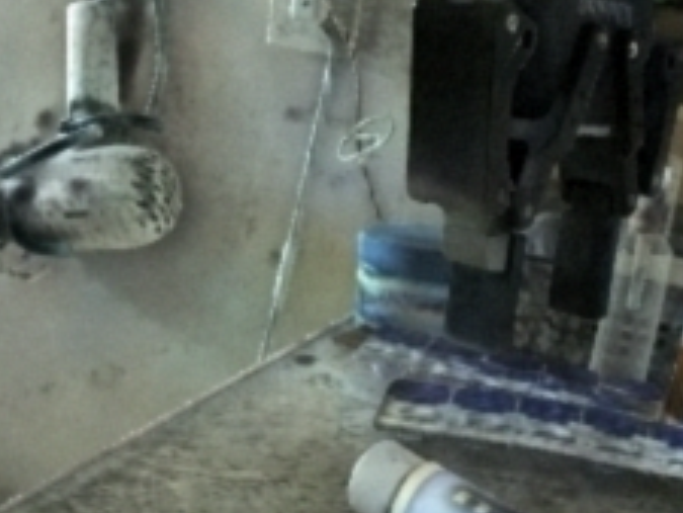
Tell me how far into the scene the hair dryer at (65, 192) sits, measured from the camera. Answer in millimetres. around 826 mm
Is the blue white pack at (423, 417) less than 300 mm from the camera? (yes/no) no
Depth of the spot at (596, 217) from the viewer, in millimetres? around 371 mm
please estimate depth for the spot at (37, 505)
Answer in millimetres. around 388 mm
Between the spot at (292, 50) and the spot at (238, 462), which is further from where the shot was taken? the spot at (292, 50)
